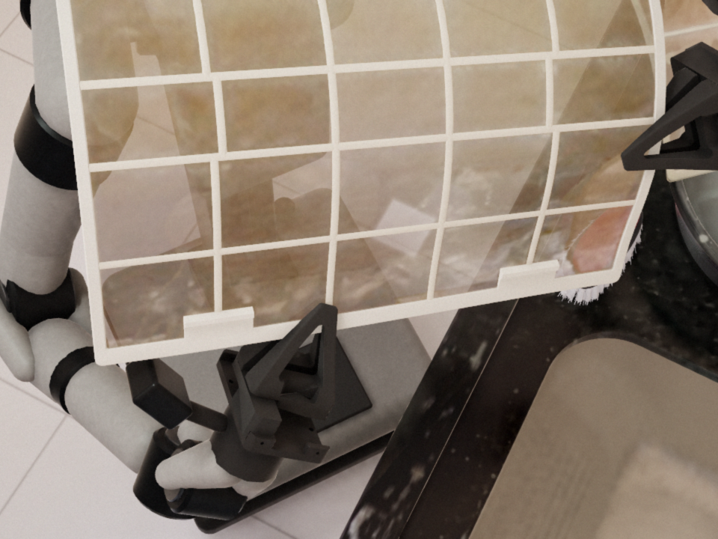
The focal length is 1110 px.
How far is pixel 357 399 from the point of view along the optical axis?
1879 mm

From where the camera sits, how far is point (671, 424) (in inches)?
50.49

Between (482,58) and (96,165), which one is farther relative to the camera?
(482,58)

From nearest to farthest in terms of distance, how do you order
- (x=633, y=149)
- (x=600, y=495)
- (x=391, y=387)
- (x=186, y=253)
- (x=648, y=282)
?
(x=186, y=253)
(x=633, y=149)
(x=648, y=282)
(x=600, y=495)
(x=391, y=387)

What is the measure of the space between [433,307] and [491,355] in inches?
13.48

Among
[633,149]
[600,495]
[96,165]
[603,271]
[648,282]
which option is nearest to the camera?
[96,165]

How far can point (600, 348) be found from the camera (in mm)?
1214

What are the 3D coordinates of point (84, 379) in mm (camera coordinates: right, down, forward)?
(-246, 98, 1007)

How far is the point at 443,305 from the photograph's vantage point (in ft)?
2.715

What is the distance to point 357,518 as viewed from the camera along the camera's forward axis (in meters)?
1.054

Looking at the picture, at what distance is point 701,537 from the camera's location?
128.4cm

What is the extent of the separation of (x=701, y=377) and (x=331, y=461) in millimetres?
883

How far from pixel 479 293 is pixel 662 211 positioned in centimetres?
47.4

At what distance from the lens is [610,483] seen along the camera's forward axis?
4.263 feet

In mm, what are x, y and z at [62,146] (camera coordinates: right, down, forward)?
(-243, -101, 918)

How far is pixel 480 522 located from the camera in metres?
1.148

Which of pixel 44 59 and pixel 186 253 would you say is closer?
pixel 186 253

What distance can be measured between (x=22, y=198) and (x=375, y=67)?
0.413 m

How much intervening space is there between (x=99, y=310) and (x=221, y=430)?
0.141 m

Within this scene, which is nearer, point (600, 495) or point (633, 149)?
point (633, 149)

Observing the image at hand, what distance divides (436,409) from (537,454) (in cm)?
17.3

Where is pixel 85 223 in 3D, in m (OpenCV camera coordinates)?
(-0.170, -0.029, 0.697)

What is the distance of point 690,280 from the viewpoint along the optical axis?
1195 millimetres
